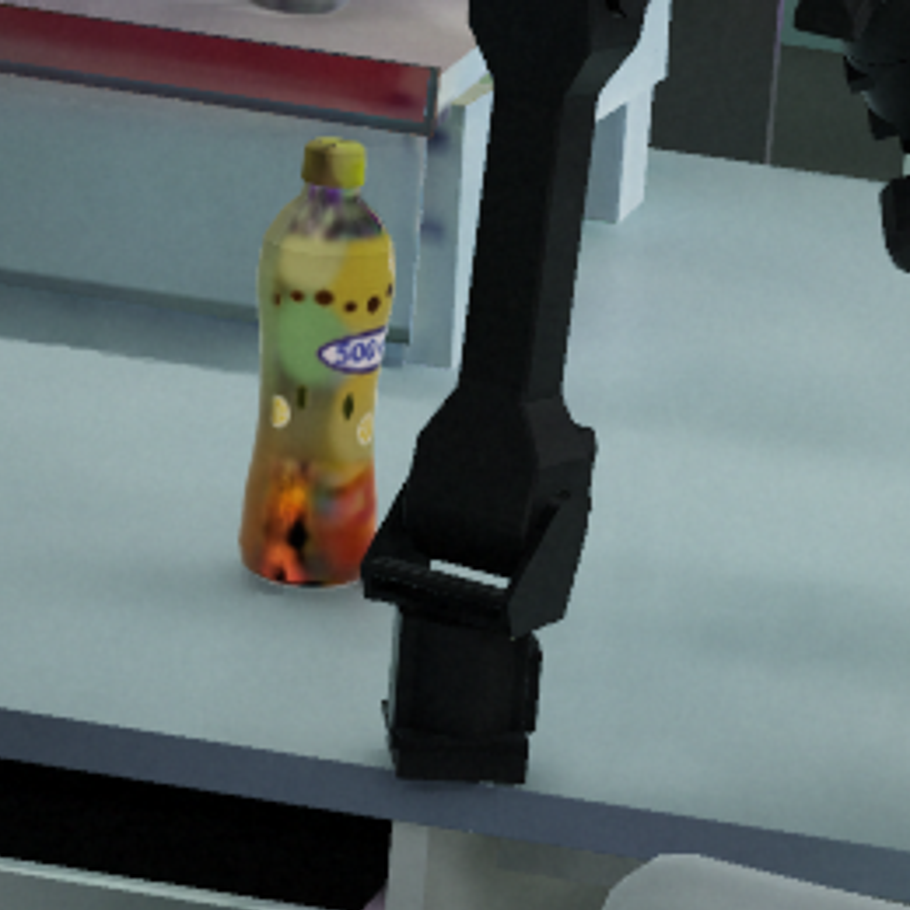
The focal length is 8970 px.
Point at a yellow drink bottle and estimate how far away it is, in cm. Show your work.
Pixel: (334, 243)
Opposite edges: (304, 587), (331, 189)
Apparent size = sqrt((331 - 304)**2 + (587 - 189)**2) = 399 px
Real size ~ 20.1 cm
Distance from the camera = focal length * real size / apparent size = 8970 * 20.1 / 399 = 451.9 cm
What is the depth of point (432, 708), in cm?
420.6
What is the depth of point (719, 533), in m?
4.642
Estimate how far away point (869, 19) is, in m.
4.406
